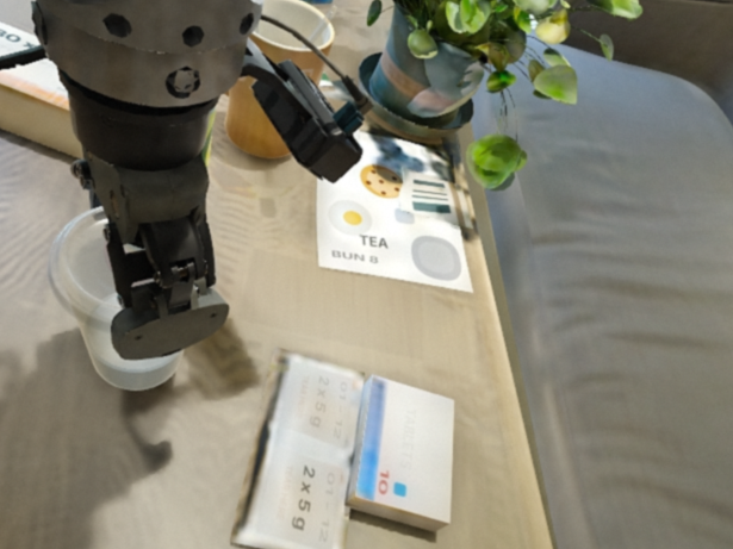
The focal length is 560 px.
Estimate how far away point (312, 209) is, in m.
0.559
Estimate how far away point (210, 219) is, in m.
0.515
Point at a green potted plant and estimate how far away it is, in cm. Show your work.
Pixel: (459, 41)
Endpoints: (391, 25), (639, 5)
Apparent size = √((639 − 391)² + (25 − 5)²) = 249 px
True size ≈ 24.1 cm
Depth = focal length × true size / apparent size = 560 × 24.1 / 249 = 54.2 cm
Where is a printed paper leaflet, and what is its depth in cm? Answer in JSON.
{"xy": [403, 245], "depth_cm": 56.1}
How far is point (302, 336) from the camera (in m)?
0.468
